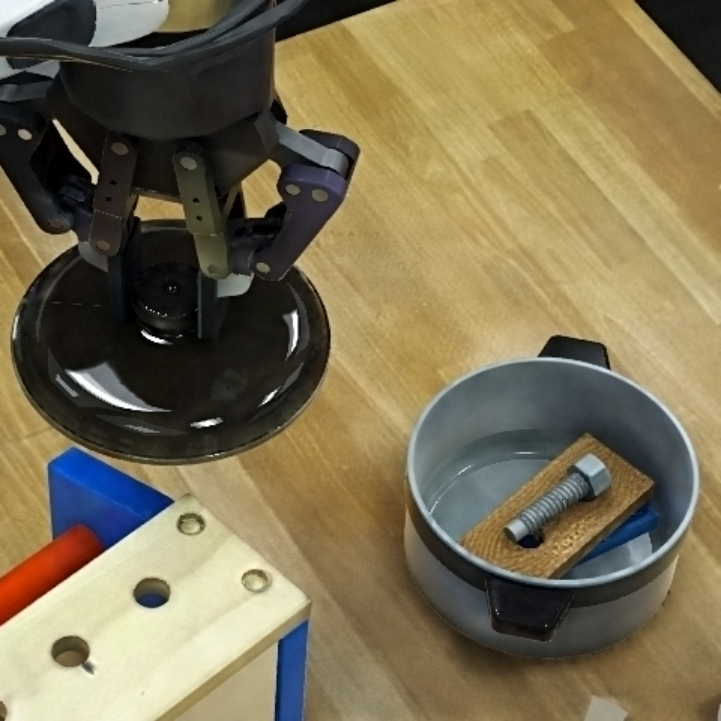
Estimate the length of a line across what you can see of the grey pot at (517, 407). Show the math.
True size ≈ 13.3 cm
Edge pixels: (436, 395), (654, 613)
Size in the image = sqrt((654 - 436)^2 + (613 - 395)^2) = 308 px
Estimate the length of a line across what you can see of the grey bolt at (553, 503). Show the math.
True size ≈ 5.4 cm
Edge pixels: (507, 538), (605, 465)
Size in the image = sqrt((605 - 507)^2 + (538 - 465)^2) = 122 px
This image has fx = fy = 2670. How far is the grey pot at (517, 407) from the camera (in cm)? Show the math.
Distance = focal length * true size / size in the image = 2670 * 13.3 / 308 = 115.3 cm
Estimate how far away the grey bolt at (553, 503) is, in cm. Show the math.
Distance = focal length * true size / size in the image = 2670 * 5.4 / 122 = 118.2 cm
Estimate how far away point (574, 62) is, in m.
1.390
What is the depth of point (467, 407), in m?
1.182
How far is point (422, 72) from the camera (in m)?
1.381
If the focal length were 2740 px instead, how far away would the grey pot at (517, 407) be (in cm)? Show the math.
Distance = focal length * true size / size in the image = 2740 * 13.3 / 308 = 118.3 cm
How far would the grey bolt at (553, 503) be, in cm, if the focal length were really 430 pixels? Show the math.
Distance = focal length * true size / size in the image = 430 * 5.4 / 122 = 19.0 cm
